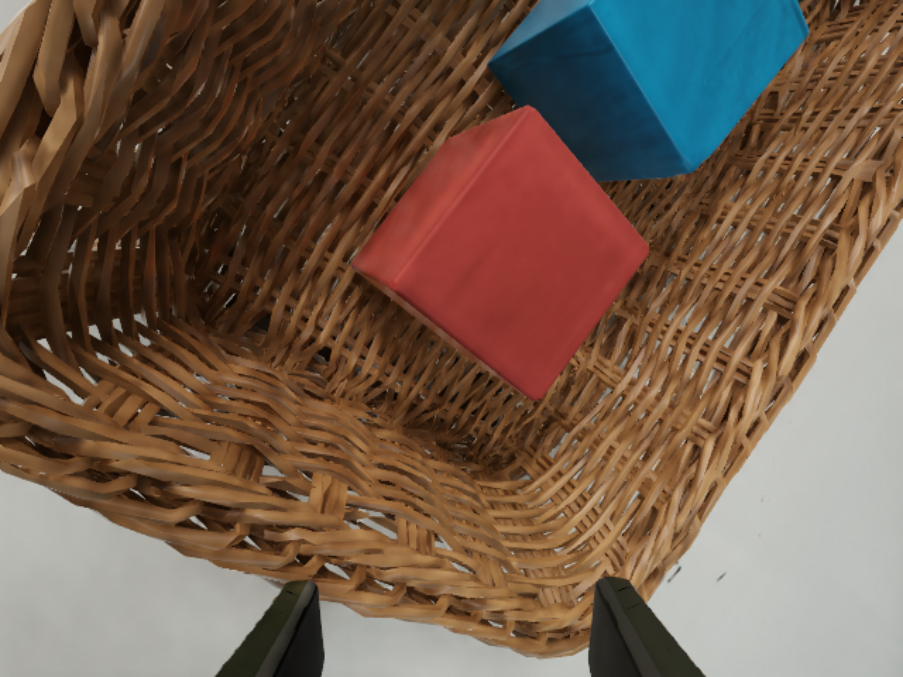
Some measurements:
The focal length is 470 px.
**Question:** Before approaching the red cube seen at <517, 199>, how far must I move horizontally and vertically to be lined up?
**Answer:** 0.013 m right, then 0.074 m up

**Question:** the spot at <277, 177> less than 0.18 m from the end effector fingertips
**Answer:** yes

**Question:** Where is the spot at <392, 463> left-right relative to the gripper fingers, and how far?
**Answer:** 0.018 m left

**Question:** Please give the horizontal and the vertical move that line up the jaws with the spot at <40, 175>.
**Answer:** 0.065 m left, then 0.079 m up

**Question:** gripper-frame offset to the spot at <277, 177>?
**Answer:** 0.050 m left, then 0.080 m up, then 0.073 m forward

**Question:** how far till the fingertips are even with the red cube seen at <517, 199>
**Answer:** 0.040 m

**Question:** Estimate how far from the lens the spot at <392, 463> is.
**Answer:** 0.140 m

